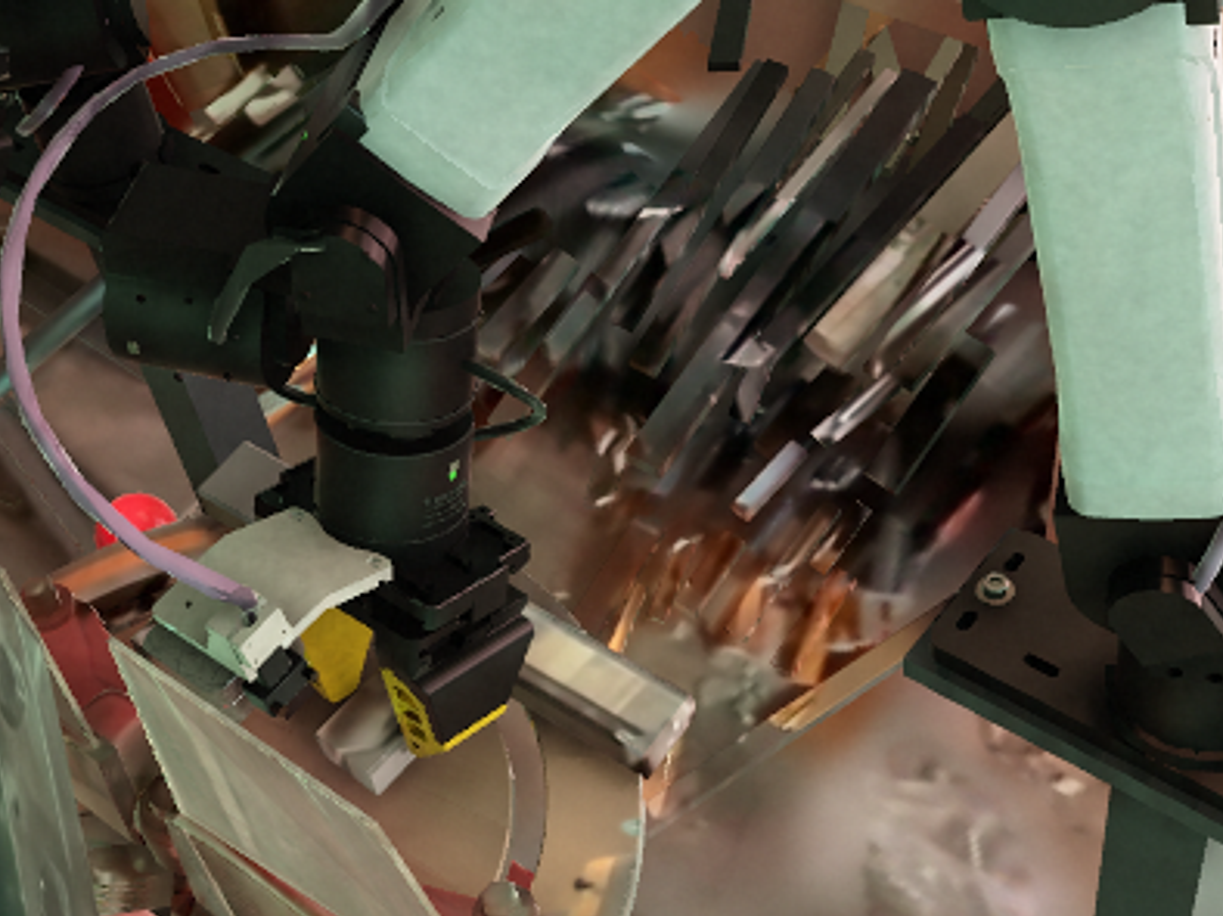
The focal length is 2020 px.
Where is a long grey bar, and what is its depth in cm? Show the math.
Position in the image: (625, 712)
Endpoints: (568, 732), (616, 652)
Apparent size = √((616 − 568)² + (732 − 652)²) = 93 px
Real size ≈ 3.7 cm
Distance from the camera = focal length × real size ÷ apparent size = 2020 × 3.7 ÷ 93 = 80.4 cm
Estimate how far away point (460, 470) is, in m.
0.729
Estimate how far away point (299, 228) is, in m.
0.623
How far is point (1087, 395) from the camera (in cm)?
61.5
